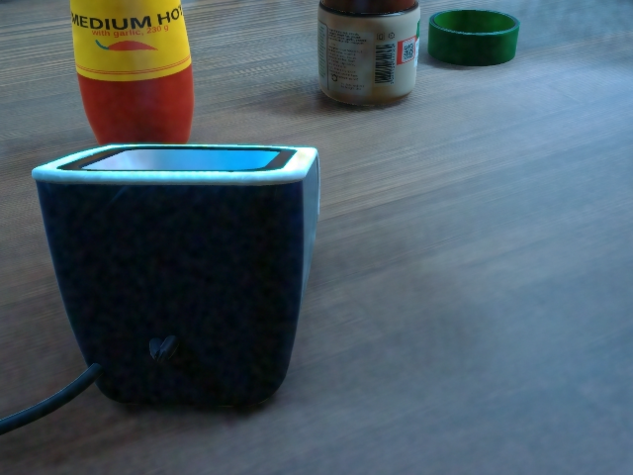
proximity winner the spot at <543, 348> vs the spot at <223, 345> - the spot at <223, 345>
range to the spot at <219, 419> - 0.275 m
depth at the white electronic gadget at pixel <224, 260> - 0.247 m
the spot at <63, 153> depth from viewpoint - 0.458 m
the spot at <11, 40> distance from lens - 0.641 m
